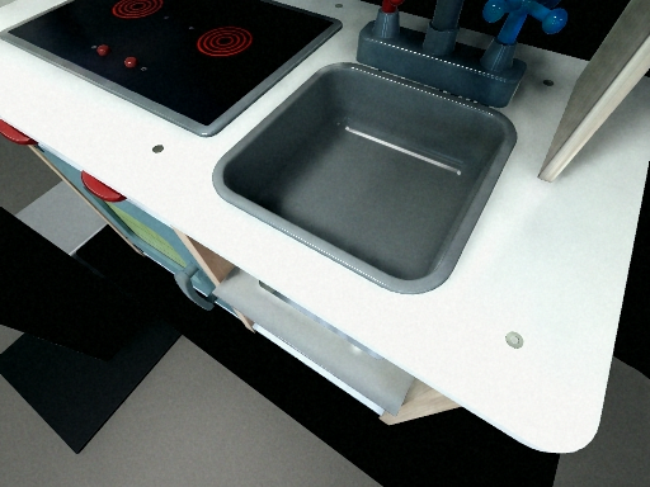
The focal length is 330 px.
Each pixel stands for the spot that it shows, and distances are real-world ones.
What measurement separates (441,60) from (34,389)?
121.0cm

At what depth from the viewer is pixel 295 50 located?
0.940 feet

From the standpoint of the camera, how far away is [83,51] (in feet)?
0.962

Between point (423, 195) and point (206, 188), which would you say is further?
point (423, 195)

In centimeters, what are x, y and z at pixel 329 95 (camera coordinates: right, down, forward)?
(0.4, -13.0, 28.8)

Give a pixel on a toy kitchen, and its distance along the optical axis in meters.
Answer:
(578, 169), 0.211 meters

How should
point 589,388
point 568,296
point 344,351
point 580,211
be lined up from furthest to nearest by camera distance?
point 344,351 > point 580,211 > point 568,296 > point 589,388

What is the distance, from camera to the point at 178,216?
19.8 centimetres

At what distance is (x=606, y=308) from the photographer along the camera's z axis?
0.163 metres

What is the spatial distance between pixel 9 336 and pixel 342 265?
127.2cm

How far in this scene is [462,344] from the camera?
0.509ft

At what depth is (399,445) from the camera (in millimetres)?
453

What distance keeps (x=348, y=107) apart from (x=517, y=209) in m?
0.176

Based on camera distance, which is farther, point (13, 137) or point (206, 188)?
point (13, 137)

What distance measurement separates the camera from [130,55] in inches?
11.34

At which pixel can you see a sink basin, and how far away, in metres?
[385,162], 0.294 metres

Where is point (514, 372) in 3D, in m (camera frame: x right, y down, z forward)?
(0.086, 0.058, 0.148)

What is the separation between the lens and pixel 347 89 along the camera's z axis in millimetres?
288

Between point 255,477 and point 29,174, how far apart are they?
1439mm
